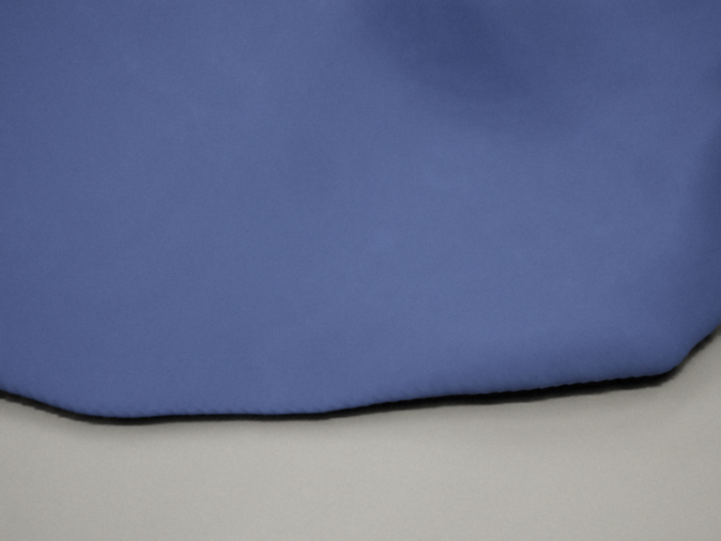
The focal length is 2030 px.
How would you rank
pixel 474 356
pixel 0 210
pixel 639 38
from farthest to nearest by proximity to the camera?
pixel 639 38 → pixel 0 210 → pixel 474 356

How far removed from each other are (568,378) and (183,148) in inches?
5.29

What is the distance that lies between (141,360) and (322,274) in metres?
0.06

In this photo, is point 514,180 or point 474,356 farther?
point 514,180

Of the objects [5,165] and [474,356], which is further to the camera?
[5,165]

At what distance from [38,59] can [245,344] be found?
12.7cm

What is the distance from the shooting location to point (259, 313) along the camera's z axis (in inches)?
22.39

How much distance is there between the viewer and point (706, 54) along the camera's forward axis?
63.1cm

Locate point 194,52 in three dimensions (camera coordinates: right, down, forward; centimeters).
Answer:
(-5.1, -6.8, 63.0)

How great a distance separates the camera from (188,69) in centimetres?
62.2

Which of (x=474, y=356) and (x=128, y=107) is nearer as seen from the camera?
(x=474, y=356)

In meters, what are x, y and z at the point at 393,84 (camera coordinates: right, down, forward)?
(0.010, -0.057, 0.621)

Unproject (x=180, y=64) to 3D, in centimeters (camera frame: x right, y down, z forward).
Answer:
(-5.5, -6.3, 62.5)

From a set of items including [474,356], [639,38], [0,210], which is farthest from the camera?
[639,38]

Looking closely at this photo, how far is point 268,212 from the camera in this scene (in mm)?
586

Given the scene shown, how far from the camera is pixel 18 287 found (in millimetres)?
573

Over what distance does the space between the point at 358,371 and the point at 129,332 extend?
65 millimetres

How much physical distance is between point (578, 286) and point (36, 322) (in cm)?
15.2

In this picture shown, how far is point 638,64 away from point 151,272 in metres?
0.17

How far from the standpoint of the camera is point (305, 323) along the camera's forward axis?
56.7cm

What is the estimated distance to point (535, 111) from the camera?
2.056 ft

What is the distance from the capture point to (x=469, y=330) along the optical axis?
559mm

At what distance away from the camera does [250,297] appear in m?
0.57
